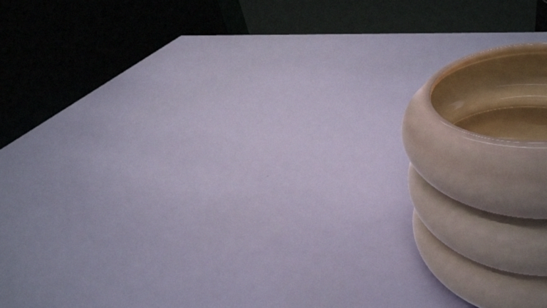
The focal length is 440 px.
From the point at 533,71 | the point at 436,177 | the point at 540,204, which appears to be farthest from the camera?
the point at 533,71

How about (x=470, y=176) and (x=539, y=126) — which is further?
(x=539, y=126)

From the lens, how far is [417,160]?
7.42 inches

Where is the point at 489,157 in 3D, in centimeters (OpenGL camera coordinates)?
(7.9, -0.1, -16.2)

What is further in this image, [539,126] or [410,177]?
[539,126]

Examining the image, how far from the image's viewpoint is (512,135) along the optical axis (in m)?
0.25

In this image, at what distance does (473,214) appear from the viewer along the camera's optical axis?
0.598ft

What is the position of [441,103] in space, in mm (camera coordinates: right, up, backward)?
(90, 27, -236)

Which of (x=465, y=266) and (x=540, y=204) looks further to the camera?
(x=465, y=266)

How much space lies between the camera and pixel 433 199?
0.20 m

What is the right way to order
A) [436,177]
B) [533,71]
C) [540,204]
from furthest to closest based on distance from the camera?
[533,71] > [436,177] > [540,204]

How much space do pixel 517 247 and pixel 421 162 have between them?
4.9 centimetres

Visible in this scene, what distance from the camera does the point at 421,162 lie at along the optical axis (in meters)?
0.19

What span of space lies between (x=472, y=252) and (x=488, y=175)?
4.2 centimetres

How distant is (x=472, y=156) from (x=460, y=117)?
0.250ft

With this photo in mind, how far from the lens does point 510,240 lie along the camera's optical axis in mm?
174

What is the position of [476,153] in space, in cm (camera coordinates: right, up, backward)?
(7.6, 0.0, -16.6)

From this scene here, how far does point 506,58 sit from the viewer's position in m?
0.23

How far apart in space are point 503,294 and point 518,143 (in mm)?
74

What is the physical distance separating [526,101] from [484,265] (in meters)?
0.09

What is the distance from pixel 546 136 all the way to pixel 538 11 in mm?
642

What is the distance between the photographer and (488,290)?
195mm

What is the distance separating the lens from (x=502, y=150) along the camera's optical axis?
0.16 metres
